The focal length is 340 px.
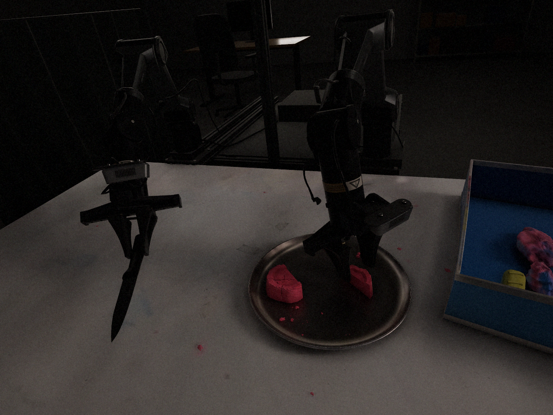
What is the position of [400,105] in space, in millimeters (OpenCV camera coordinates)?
(508, -417, 1405)

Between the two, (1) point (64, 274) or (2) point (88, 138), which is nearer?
(1) point (64, 274)

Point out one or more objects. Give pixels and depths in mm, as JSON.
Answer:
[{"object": "pink dough", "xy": [362, 275], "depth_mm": 553}, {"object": "black knife", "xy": [134, 272], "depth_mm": 521}]

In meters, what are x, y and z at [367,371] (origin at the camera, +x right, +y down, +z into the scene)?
(0.116, 0.211, 0.439)

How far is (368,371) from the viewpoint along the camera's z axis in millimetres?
439

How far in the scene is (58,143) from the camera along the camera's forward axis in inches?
62.78

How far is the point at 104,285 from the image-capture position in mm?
629

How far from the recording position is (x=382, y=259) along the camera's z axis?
608mm

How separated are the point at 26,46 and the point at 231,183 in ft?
3.980

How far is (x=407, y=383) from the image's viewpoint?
421 millimetres

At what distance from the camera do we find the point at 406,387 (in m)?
0.416

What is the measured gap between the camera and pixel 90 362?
0.489m

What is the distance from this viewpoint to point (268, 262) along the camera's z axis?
62.8cm

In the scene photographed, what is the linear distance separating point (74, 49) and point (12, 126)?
1.561 ft

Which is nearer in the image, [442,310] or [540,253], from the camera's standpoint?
[442,310]

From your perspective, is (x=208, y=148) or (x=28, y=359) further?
(x=208, y=148)

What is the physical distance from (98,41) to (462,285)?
2000 millimetres

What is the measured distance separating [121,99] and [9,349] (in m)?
0.452
